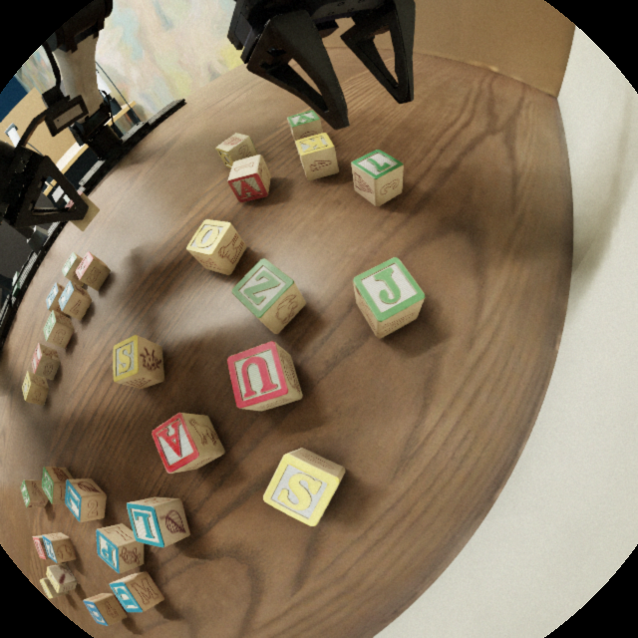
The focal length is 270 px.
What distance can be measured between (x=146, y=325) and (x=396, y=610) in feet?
0.954

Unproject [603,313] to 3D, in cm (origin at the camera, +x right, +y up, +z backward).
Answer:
(16.0, 0.3, -9.0)

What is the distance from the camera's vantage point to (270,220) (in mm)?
215

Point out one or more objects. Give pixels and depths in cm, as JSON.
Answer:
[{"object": "green topped letter block", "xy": [385, 171], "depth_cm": 17.3}]

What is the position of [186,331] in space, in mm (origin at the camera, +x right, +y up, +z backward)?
(-102, -10, -191)

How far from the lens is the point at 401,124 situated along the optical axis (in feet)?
0.794

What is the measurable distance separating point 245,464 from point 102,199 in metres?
0.495

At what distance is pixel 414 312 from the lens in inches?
5.76

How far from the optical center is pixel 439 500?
0.391 ft

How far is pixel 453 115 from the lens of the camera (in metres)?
0.239

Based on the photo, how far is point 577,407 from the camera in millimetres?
86

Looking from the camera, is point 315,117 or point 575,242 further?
point 315,117

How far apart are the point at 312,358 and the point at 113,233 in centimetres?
32.7

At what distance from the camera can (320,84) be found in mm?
106

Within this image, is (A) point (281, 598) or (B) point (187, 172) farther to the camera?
(B) point (187, 172)

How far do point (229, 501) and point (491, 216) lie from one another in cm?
28.6

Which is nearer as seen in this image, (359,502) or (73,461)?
(359,502)

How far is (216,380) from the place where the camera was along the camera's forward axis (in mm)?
172
